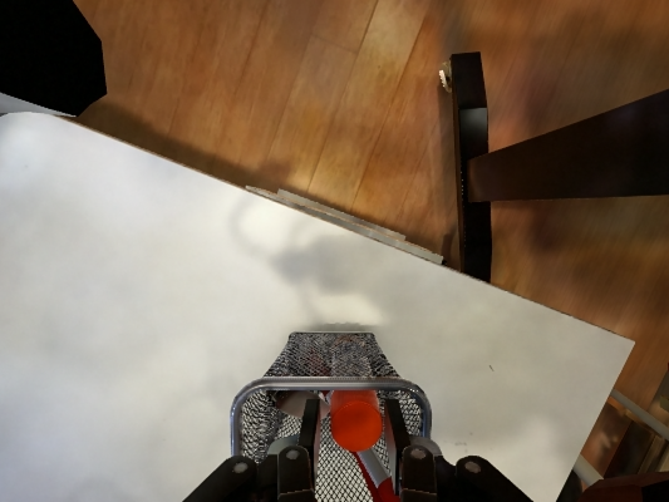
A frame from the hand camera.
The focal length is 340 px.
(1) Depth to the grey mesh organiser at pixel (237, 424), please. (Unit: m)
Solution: 0.167 m
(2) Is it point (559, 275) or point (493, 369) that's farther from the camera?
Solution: Point (559, 275)
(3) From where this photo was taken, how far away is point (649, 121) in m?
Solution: 0.339 m
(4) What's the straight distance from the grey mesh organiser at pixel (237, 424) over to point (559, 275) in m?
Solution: 1.121 m
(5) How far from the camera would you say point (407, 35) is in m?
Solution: 0.937 m
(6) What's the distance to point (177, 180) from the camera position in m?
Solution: 0.261 m
